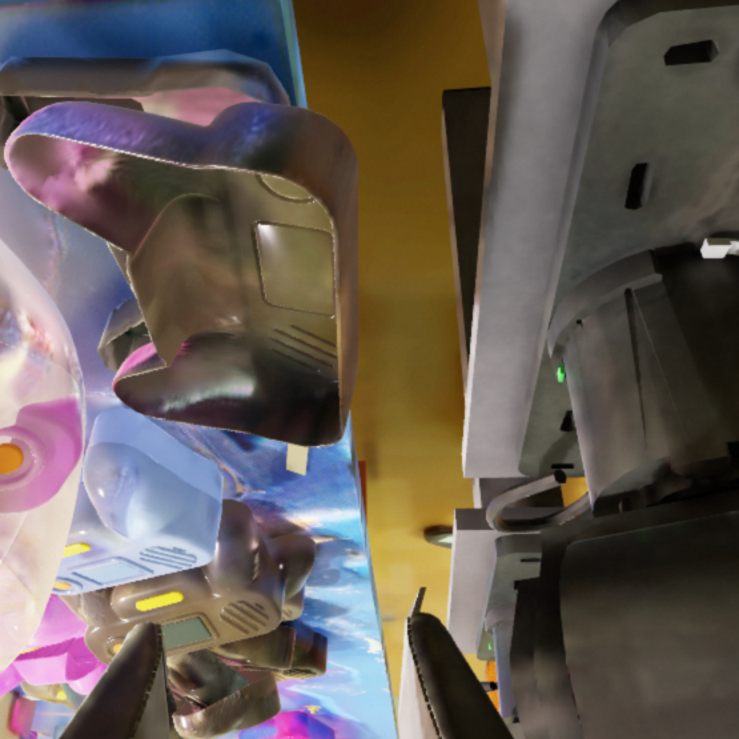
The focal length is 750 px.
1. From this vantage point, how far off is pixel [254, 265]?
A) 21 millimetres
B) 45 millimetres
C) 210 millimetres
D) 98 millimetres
C
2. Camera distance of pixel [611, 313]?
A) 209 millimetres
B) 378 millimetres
A
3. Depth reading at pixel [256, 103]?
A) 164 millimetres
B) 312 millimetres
A
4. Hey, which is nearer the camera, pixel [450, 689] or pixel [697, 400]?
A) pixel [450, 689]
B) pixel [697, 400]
A
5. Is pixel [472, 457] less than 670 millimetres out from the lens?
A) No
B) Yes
B
